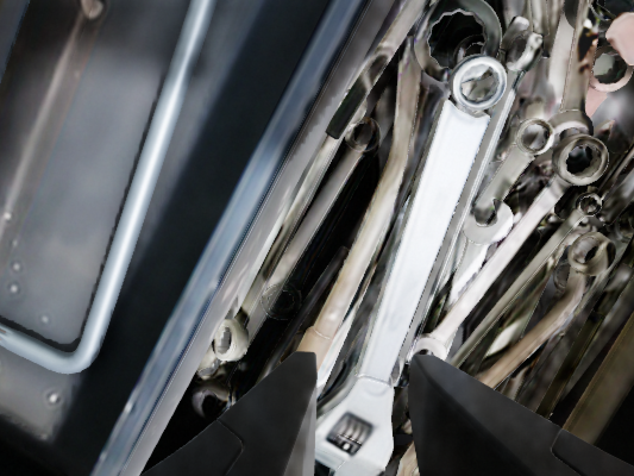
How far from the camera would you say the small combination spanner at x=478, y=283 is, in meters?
Close to 0.284 m.
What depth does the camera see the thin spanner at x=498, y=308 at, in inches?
Roughly 11.4 in from the viewpoint.
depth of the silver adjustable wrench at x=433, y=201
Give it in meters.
It's roughly 0.260 m from the lens.
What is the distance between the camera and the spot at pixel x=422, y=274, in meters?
The spot at pixel x=422, y=274 sits about 0.273 m away.
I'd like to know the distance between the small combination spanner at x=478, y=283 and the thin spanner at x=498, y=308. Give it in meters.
approx 0.018 m
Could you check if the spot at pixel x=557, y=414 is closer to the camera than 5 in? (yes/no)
No
